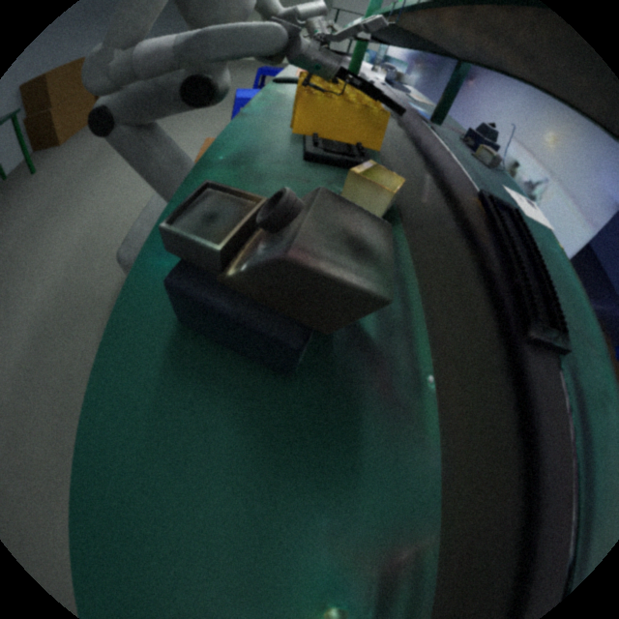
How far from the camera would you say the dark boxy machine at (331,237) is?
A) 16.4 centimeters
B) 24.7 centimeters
A
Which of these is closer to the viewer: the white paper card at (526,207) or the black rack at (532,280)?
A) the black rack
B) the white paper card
A
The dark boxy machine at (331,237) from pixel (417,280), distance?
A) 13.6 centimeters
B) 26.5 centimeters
B
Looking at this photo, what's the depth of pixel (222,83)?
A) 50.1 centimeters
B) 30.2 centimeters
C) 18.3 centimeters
A
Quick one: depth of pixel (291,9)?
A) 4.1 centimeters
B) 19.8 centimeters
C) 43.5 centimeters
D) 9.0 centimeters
C
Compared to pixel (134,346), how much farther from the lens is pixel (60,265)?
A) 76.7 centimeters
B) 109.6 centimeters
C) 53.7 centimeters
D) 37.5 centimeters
A
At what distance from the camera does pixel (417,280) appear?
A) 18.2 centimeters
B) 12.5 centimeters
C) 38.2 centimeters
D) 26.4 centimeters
C
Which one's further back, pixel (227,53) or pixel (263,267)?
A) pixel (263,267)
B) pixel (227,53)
B
